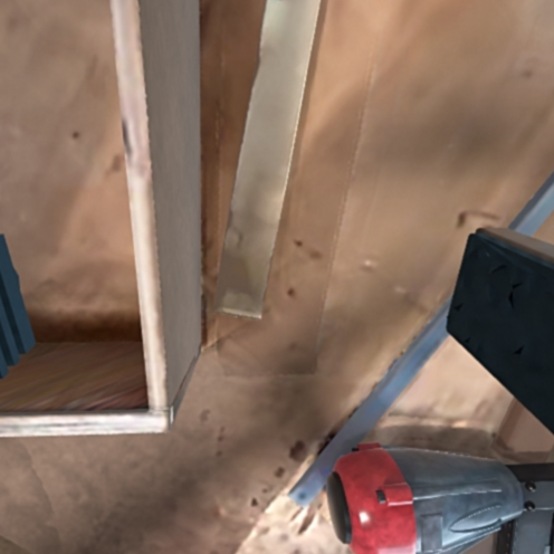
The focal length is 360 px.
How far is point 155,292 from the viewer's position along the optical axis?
18.5 cm

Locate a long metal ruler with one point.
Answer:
[305, 490]

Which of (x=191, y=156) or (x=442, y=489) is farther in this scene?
(x=442, y=489)

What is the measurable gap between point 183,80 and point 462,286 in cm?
25.7

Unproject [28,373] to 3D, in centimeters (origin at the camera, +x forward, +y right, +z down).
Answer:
(26.9, -19.6, 7.6)

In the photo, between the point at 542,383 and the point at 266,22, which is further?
the point at 266,22

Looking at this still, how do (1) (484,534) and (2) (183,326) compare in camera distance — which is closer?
(2) (183,326)

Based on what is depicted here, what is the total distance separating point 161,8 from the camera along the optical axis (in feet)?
0.621

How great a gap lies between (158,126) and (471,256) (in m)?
0.162

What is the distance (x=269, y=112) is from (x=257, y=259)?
14.1 cm

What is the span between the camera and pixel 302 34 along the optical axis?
34.9 centimetres

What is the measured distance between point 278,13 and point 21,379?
38.5cm

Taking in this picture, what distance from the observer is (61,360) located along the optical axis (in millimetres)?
305

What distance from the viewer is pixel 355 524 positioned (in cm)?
32.2

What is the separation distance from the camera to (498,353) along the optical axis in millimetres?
65

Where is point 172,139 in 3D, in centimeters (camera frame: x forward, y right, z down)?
(21.8, -6.4, -8.3)

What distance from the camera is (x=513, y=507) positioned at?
34.8cm

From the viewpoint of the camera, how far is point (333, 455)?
15.80 inches
